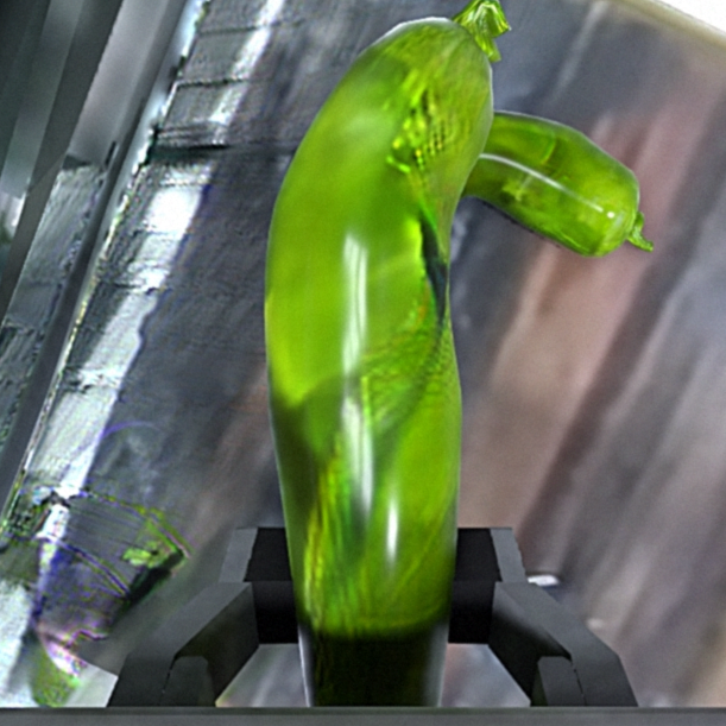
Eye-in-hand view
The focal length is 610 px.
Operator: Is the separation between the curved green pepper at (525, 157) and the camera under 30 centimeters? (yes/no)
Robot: yes
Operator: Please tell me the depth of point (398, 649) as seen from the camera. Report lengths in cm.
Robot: 11
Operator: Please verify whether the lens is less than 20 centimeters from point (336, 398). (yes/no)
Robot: yes
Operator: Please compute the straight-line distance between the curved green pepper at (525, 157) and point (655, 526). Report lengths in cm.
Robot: 18
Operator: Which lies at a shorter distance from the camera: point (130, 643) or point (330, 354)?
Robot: point (330, 354)
